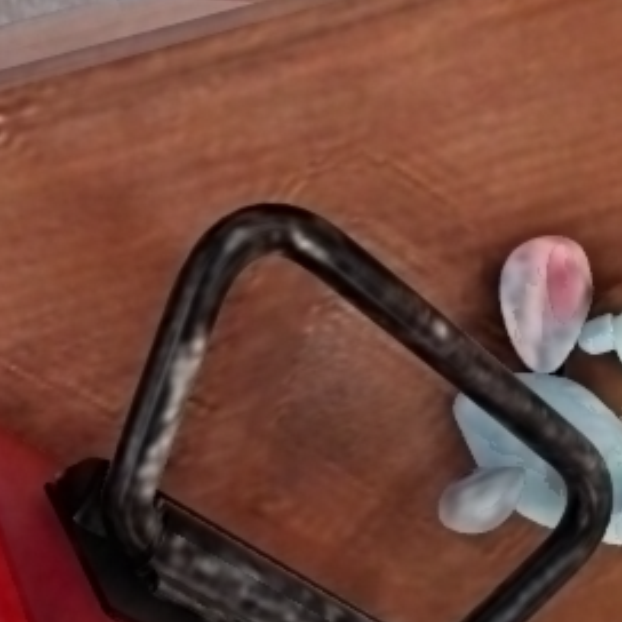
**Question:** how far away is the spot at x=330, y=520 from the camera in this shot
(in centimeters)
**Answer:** Around 23.6 cm.

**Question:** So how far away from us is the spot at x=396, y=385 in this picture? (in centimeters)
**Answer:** Around 23.4 cm.

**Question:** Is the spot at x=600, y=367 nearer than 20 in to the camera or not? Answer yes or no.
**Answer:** Yes.

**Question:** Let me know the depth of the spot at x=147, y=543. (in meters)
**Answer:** Around 0.169 m.

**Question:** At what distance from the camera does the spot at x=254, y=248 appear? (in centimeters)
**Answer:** Around 16.5 cm.

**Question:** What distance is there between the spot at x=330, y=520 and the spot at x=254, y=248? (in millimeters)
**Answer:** Around 91 mm.

